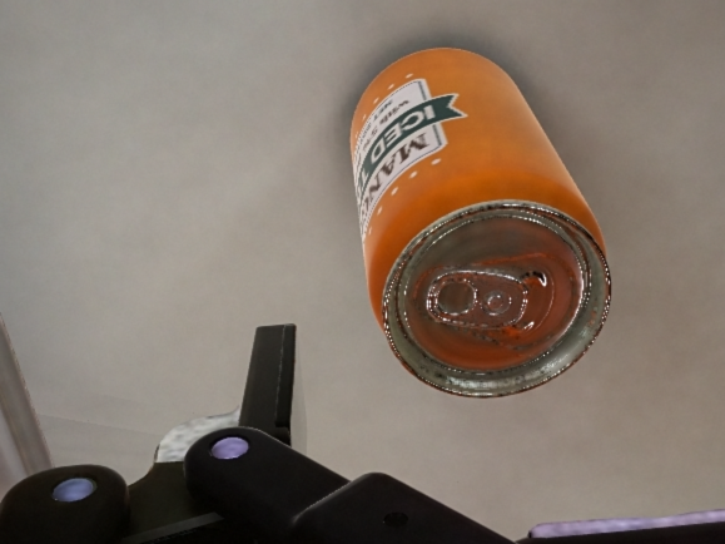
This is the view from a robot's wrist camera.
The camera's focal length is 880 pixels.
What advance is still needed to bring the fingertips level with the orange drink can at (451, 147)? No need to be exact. Roughly 2 in ahead of the tips.
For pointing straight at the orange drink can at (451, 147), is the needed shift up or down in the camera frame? Up, in the image.
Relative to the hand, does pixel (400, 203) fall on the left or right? The answer is left.
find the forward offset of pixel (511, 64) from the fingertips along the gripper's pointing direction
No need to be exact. Around 5 in forward.
